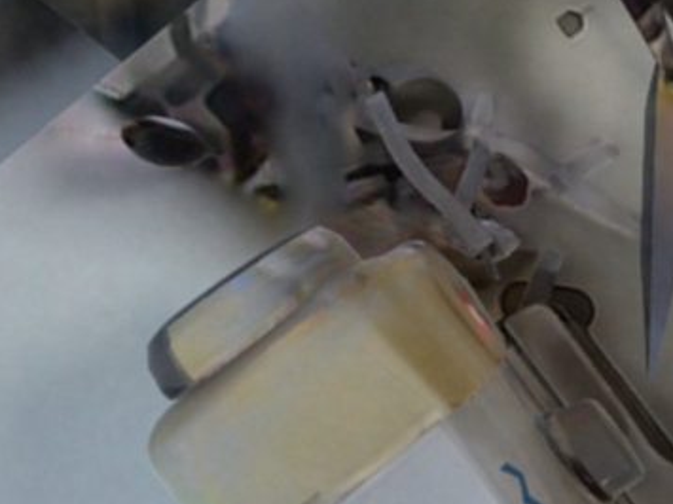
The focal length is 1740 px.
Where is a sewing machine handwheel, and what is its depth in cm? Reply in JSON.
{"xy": [200, 324], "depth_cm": 61.7}
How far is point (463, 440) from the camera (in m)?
0.599
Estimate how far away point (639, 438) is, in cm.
72.7
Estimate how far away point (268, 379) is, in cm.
60.3
